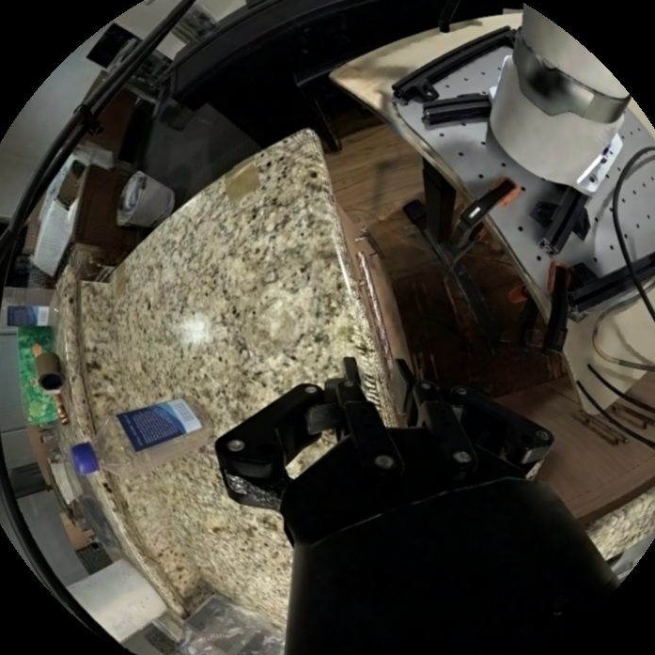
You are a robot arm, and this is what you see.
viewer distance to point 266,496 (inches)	3
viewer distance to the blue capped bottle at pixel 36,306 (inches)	11
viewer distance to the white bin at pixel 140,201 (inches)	52
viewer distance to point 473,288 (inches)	34
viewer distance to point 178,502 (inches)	14
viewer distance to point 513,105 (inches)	6
